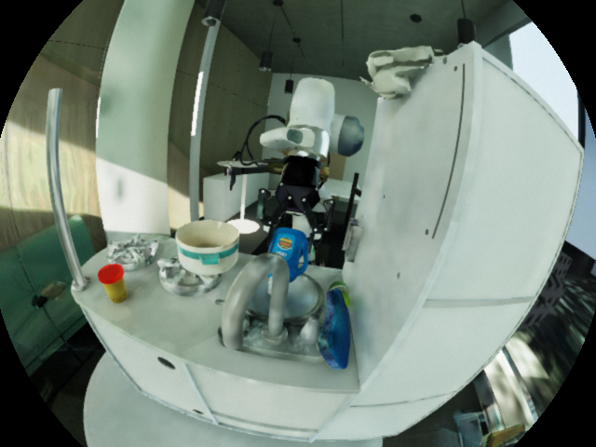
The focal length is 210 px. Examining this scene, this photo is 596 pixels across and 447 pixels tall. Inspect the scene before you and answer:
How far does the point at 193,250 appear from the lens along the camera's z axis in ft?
1.054

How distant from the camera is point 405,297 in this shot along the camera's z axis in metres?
0.176

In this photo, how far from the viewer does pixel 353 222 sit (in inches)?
15.67

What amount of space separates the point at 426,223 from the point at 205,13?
1.956 metres

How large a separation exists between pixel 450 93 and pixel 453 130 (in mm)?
37

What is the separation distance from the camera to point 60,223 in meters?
0.195

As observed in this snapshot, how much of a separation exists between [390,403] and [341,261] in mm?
1043

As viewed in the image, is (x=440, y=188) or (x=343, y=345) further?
(x=343, y=345)

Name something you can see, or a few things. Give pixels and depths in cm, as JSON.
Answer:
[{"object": "cream pot", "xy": [214, 253], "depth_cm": 33.2}, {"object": "white cabinet", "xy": [462, 232], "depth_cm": 13.8}, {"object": "cloth", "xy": [393, 65], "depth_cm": 19.3}, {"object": "yellow jar", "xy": [121, 295], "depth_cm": 25.6}]

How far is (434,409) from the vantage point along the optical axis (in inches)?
10.71

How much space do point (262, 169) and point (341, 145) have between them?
91.2 cm

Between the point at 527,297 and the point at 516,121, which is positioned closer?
the point at 516,121

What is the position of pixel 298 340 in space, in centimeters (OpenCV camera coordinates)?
(0.1, 16.1, 26.5)

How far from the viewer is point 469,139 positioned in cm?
10.8

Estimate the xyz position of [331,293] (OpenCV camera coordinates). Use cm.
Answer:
(5.0, 10.3, 29.8)

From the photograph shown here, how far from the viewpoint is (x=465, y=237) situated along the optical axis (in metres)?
0.139

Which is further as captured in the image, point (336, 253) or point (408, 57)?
point (336, 253)

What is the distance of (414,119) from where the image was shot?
0.642 ft
